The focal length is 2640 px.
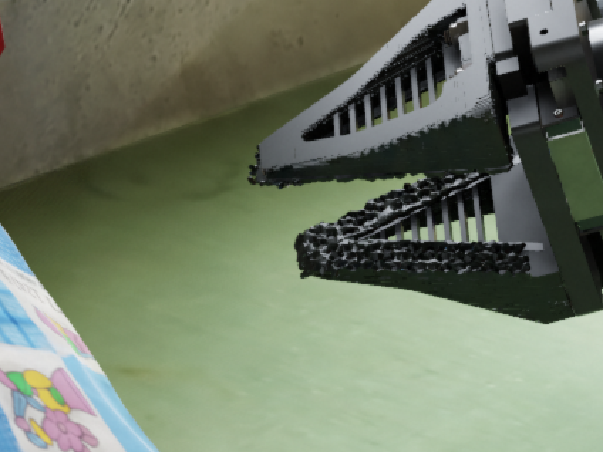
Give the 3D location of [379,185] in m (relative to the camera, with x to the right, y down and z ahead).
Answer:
(0.030, -0.016, 1.026)

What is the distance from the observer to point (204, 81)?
3.522 feet

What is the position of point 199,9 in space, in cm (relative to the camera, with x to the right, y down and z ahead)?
(-4.1, -8.7, 105.6)

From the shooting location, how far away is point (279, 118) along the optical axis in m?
1.086

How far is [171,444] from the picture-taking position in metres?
0.818

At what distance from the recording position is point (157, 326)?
89.5cm

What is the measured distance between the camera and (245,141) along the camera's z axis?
106.0 centimetres

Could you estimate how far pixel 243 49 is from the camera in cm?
108.7

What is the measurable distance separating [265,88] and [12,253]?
1.234 ft

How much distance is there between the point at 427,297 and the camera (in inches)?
36.70

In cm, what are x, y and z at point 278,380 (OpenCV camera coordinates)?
(-0.8, 5.0, 86.4)

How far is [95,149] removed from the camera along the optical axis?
3.394ft

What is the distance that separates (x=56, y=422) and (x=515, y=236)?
15.8 cm

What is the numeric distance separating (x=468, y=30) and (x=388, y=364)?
17.9 centimetres

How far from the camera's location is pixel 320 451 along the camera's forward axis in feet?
2.692
